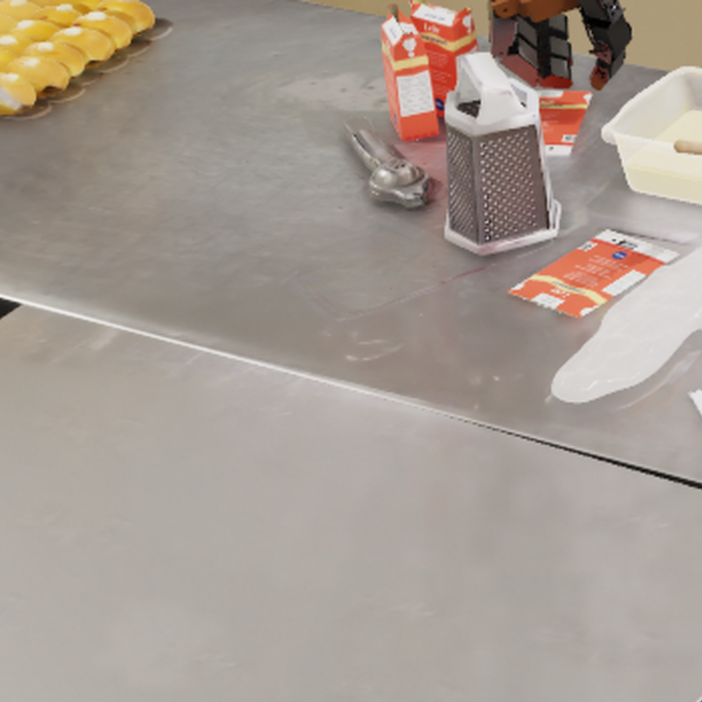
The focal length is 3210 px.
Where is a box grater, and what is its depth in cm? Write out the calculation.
Location: (515, 182)
Edges: (502, 72), (502, 251)
Size in pixels = 251 − 72 = 179 px
Actual size ≈ 19.7 cm
Distance = focal length × actual size / size in pixels = 3210 × 19.7 / 179 = 353.3 cm
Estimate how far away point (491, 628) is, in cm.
288.4
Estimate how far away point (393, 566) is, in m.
2.983
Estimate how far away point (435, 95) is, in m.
3.756
